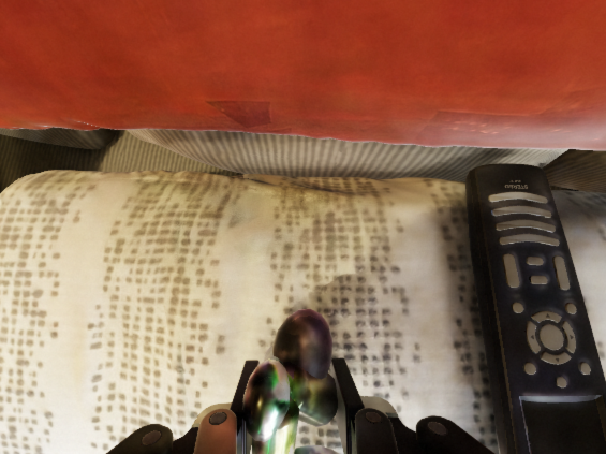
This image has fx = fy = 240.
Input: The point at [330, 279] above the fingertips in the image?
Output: Yes.
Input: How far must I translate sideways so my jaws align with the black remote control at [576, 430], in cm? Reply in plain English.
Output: Measured sideways from the fingers, the position of the black remote control at [576, 430] is 14.8 centimetres to the right.
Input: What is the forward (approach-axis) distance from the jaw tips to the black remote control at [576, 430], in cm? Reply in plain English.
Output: Along the gripper's pointing direction, the black remote control at [576, 430] lies ahead of the fingertips by 0.5 centimetres.
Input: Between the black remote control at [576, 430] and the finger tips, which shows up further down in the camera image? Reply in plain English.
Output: The black remote control at [576, 430] is further down in the camera image.
